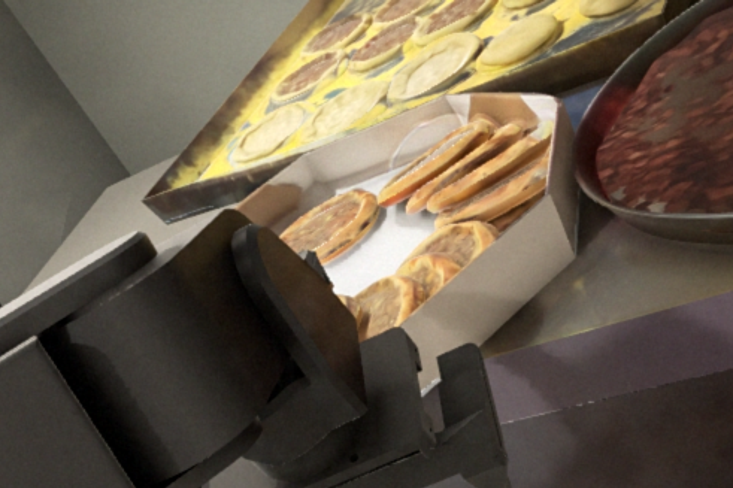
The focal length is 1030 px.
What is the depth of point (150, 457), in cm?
31.6
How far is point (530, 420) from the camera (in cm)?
62.3
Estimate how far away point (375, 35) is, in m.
1.22
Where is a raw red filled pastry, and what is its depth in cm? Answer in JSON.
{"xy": [356, 27], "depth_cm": 131.8}
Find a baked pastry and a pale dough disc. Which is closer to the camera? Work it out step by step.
Baked pastry: pixel (500, 167), depth ≈ 69.8 cm
Pale dough disc: pixel (544, 27), depth ≈ 93.8 cm
Depths: 69.8 < 93.8
Answer: baked pastry
